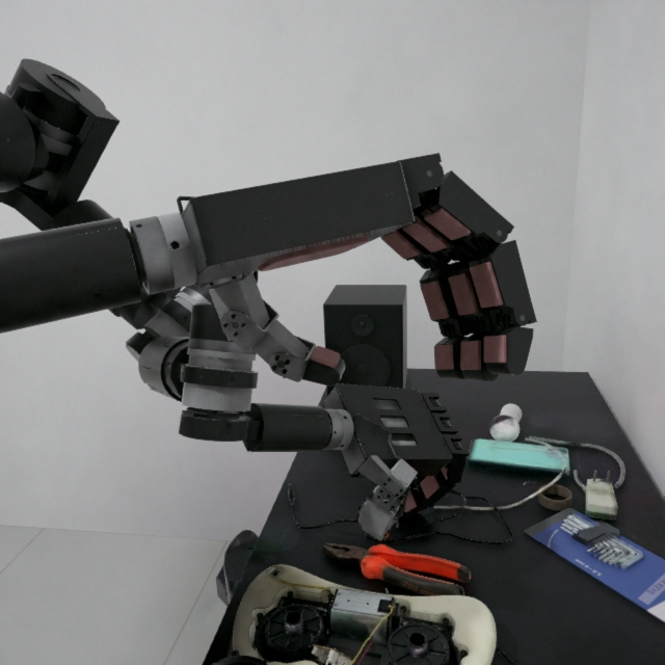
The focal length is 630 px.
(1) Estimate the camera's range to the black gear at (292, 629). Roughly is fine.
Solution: 27 inches
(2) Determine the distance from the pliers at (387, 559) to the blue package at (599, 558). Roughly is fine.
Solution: 11 inches
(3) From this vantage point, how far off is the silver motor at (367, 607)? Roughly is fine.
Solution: 28 inches
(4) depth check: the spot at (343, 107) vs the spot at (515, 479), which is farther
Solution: the spot at (343, 107)
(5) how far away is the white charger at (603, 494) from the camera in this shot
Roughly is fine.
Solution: 38 inches
